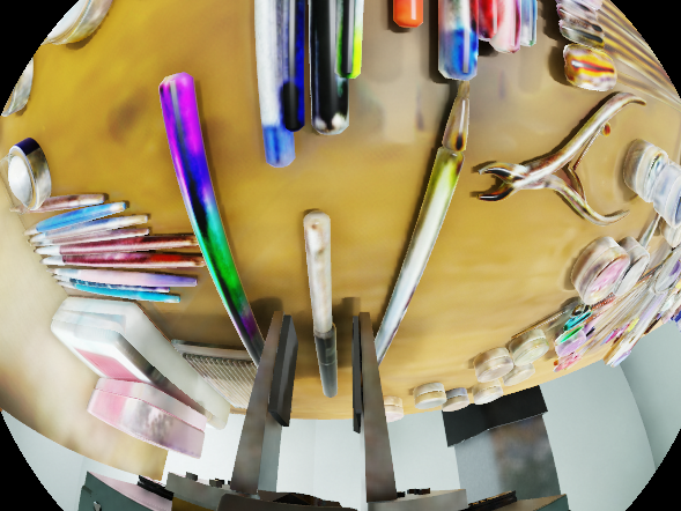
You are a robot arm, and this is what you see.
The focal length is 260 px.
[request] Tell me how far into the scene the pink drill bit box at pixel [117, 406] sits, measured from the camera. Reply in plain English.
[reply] About 0.105 metres from the camera.
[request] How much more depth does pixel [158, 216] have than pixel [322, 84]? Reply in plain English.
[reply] 0.034 metres behind.
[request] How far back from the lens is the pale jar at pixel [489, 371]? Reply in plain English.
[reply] It's roughly 0.139 metres from the lens.
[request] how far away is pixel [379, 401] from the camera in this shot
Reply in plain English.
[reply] About 0.072 metres from the camera.
